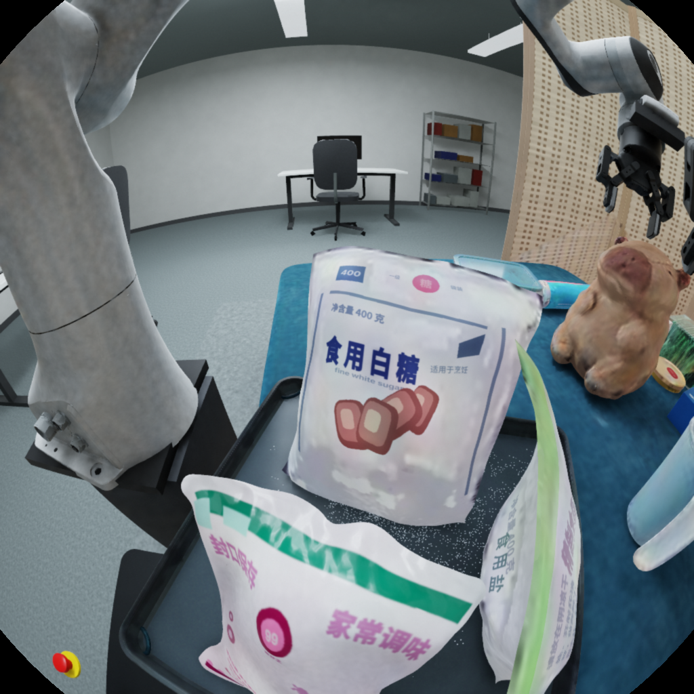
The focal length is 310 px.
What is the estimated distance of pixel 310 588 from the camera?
7.6cm

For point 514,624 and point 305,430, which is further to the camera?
point 305,430

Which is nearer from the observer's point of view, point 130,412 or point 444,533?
point 444,533

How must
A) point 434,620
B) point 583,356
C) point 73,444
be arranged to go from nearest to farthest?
point 434,620
point 73,444
point 583,356

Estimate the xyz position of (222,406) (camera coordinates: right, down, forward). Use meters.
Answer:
(-0.154, 0.074, 0.356)

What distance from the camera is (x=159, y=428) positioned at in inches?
8.99

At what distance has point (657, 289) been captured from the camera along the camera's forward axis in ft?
0.663

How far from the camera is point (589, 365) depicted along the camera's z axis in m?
0.280

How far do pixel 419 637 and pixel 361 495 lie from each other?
4.90 inches

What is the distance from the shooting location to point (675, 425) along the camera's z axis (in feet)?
0.732

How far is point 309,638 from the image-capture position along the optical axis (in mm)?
64

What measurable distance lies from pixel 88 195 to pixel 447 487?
291 mm

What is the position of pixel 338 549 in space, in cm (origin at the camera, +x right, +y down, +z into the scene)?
(-0.3, 6.8, 8.8)

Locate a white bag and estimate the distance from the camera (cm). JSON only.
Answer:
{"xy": [413, 351], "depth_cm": 16.4}

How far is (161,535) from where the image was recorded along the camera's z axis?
31.5cm

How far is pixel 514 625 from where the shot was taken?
0.245 ft

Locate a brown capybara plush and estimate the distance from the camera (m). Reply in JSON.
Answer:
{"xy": [640, 300], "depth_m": 0.219}

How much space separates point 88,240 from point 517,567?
0.987 feet

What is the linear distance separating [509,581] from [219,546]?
127 millimetres
